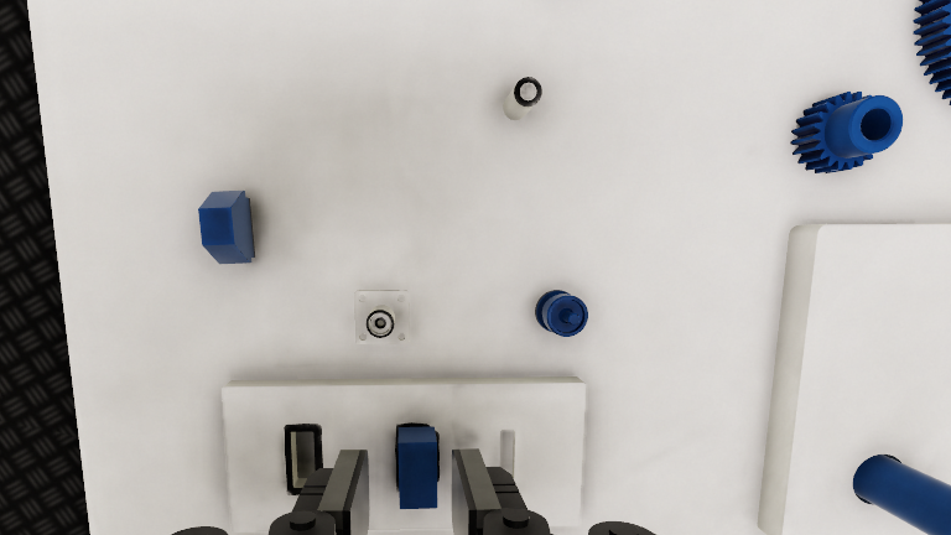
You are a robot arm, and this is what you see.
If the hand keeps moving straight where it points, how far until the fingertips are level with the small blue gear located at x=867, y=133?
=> Approx. 0.042 metres
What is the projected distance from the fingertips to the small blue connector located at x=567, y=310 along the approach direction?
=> Approx. 0.038 metres
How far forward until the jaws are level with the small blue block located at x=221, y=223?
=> Approx. 0.025 metres
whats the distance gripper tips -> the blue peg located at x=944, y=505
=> Approx. 0.147 metres
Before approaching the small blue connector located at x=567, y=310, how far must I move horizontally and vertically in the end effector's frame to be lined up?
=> Right: 0.048 metres; up: 0.042 metres
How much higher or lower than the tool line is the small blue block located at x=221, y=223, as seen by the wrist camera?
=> Up: 0.067 metres
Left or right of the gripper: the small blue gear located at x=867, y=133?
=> Right
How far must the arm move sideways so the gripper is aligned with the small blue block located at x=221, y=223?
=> Left: 0.051 metres
